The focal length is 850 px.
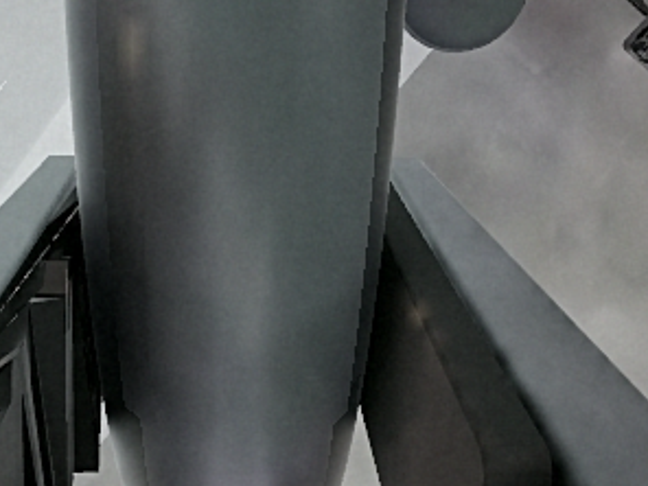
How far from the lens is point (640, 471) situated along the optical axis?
0.129ft

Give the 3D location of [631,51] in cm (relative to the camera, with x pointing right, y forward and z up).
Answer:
(22.2, 64.5, 14.1)

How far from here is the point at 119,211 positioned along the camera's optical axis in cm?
5.4

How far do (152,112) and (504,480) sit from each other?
0.03 metres

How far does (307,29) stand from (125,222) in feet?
0.06

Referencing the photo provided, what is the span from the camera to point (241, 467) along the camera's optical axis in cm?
6.6

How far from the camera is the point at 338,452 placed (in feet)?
0.24

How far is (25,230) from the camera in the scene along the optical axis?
0.06m

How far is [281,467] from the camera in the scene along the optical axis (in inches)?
2.67

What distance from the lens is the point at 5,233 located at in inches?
2.42

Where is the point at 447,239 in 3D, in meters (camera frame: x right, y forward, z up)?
(0.009, 0.064, 0.000)

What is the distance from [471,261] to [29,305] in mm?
30

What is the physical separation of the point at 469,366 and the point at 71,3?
1.26 inches

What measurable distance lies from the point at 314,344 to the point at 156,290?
0.039ft

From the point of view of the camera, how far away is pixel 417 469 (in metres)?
0.06

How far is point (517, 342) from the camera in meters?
0.05

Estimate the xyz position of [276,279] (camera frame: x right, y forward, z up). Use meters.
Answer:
(-0.003, 0.055, -0.002)
